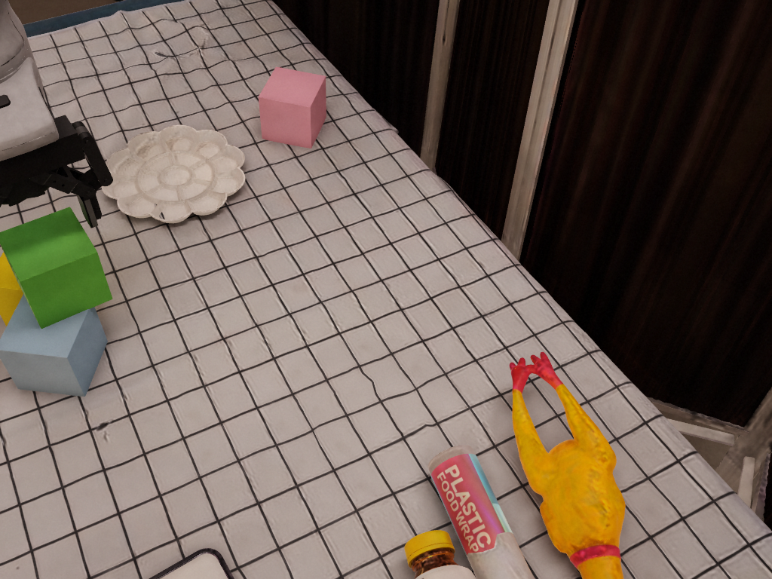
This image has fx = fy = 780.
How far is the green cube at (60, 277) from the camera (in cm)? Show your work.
Real size: about 9.8 cm
Edge pixels: (36, 219), (76, 313)
Size in the image = sqrt((76 - 36)^2 + (313 - 219)^2) = 102 px
Depth = focal length * real size / size in the image = 780 * 9.8 / 102 = 74.9 cm
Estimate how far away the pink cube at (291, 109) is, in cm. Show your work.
Real size: about 9.7 cm
Edge pixels: (285, 143), (299, 70)
Size in the image = sqrt((299 - 285)^2 + (143 - 70)^2) = 74 px
Depth = focal length * real size / size in the image = 780 * 9.7 / 74 = 102.2 cm
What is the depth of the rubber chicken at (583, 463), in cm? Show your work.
Real size: about 8.2 cm
Edge pixels: (529, 484), (614, 452)
Size in the image = sqrt((614 - 529)^2 + (484 - 452)^2) = 91 px
Depth = focal length * real size / size in the image = 780 * 8.2 / 91 = 70.3 cm
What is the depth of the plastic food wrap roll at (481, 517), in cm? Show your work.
Real size: about 4.5 cm
Edge pixels: (454, 530), (501, 508)
Size in the image = sqrt((501 - 454)^2 + (530 - 508)^2) = 52 px
Depth = focal length * real size / size in the image = 780 * 4.5 / 52 = 67.5 cm
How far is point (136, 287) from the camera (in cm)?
87.2
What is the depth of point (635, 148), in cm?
100.5
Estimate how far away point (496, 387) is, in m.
0.813
